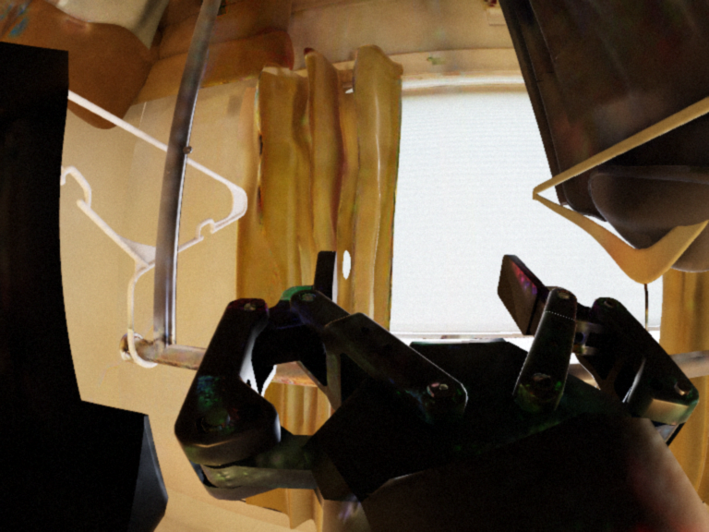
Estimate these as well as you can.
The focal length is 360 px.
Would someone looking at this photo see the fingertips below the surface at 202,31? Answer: yes
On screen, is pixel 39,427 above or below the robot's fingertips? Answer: below
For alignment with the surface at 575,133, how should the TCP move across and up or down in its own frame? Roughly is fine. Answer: 0.20 m to the right and 0.06 m up
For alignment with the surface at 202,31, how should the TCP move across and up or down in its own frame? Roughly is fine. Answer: 0.21 m to the left and 0.17 m up
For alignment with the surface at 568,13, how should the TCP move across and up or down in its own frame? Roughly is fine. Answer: 0.19 m to the right and 0.19 m up
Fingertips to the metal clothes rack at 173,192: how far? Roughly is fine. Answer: 0.27 m
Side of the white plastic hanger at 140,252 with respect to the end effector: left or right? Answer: left
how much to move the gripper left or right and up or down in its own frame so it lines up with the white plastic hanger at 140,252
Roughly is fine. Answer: 0.24 m to the left and 0.05 m down
